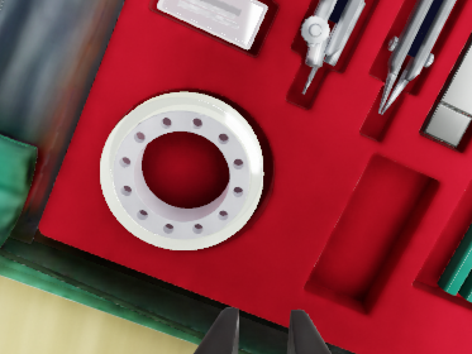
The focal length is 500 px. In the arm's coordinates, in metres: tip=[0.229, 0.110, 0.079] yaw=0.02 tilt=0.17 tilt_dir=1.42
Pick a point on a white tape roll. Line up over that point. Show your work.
White tape roll: at (247, 170)
Where the gripper would land: (262, 240)
Offset right in the picture ~ -0.005 m
Offset up in the picture ~ 0.022 m
Picture right, in the arm's axes = (cos(yaw), sin(yaw)) = (cos(0.02), sin(0.02)) = (1.000, 0.020)
Picture up, in the arm's axes = (-sin(yaw), cos(yaw)) = (-0.020, 1.000)
Move = offset right * picture right + offset up * picture up = -0.005 * (1.000, 0.020) + 0.022 * (-0.020, 1.000) = (-0.005, 0.022) m
Target = tip + move = (0.229, 0.110) + (-0.005, 0.022) = (0.224, 0.132) m
Distance to move = sqrt((-0.005)**2 + 0.022**2) = 0.023 m
Lined up to begin with (within 0.02 m)? 0.023 >= 0.02, so no
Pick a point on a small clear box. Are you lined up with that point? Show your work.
Small clear box: at (230, 15)
Where the gripper would land: (262, 240)
Offset right in the picture ~ -0.011 m
Offset up in the picture ~ 0.063 m
Picture right, in the arm's axes = (cos(yaw), sin(yaw)) = (cos(0.02), sin(0.02)) = (1.000, 0.020)
Picture up, in the arm's axes = (-sin(yaw), cos(yaw)) = (-0.020, 1.000)
Move = offset right * picture right + offset up * picture up = -0.011 * (1.000, 0.020) + 0.063 * (-0.020, 1.000) = (-0.012, 0.063) m
Target = tip + move = (0.229, 0.110) + (-0.012, 0.063) = (0.217, 0.173) m
Distance to move = sqrt((-0.012)**2 + 0.063**2) = 0.064 m
Lined up (within 0.02 m)? 0.064 >= 0.02, so no
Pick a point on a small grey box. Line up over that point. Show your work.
Small grey box: at (456, 99)
Where the gripper would land: (262, 240)
Offset right in the picture ~ 0.052 m
Offset up in the picture ~ 0.044 m
Picture right, in the arm's axes = (cos(yaw), sin(yaw)) = (cos(0.02), sin(0.02)) = (1.000, 0.020)
Picture up, in the arm's axes = (-sin(yaw), cos(yaw)) = (-0.020, 1.000)
Move = offset right * picture right + offset up * picture up = 0.052 * (1.000, 0.020) + 0.044 * (-0.020, 1.000) = (0.051, 0.045) m
Target = tip + move = (0.229, 0.110) + (0.051, 0.045) = (0.280, 0.155) m
Distance to move = sqrt(0.051**2 + 0.045**2) = 0.068 m
Lined up to begin with (within 0.02 m)? 0.068 >= 0.02, so no
